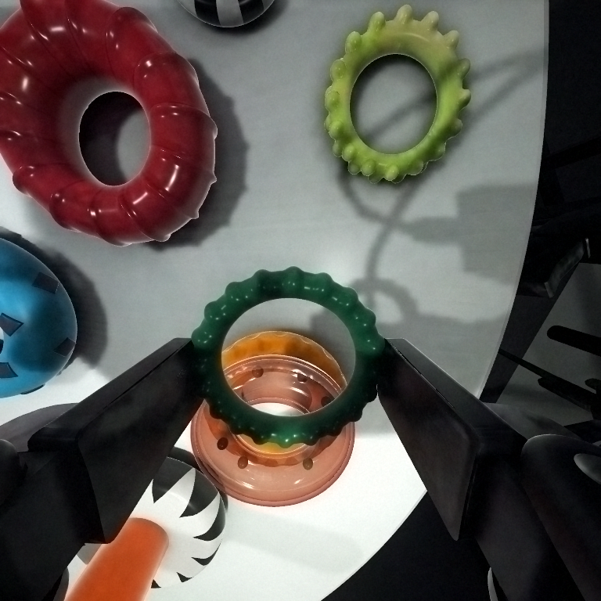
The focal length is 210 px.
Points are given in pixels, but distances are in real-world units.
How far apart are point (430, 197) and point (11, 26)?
18.8 centimetres

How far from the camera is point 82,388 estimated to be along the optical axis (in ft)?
0.463

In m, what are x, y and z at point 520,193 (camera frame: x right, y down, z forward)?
(0.120, -0.058, 0.113)

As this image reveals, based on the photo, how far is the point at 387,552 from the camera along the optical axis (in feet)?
3.585

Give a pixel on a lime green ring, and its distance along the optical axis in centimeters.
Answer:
(451, 97), 9.5 centimeters

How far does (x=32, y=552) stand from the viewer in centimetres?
2.6

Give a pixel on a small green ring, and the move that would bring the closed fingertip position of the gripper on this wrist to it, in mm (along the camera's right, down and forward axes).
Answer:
(265, 290), offset (-6, -23, -17)

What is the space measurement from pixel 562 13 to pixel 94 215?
2004 mm

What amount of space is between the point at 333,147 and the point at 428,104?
52mm

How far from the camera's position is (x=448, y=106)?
0.316 feet

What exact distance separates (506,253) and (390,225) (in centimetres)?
7.0

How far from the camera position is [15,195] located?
115 millimetres

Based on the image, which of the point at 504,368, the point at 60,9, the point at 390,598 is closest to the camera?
the point at 60,9

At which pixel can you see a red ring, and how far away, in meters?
[72,44], 0.080 meters

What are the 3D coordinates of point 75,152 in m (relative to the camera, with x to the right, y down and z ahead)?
(-0.107, -0.070, 0.099)

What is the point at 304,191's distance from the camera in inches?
4.48

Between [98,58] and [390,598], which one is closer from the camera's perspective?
[98,58]

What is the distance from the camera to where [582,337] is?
11.45 inches

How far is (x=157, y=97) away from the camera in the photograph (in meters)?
0.082

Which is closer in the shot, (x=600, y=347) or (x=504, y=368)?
(x=600, y=347)
